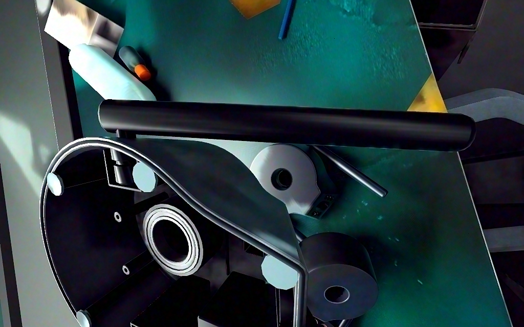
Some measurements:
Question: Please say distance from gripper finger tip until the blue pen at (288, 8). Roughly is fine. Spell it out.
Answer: Seventeen inches

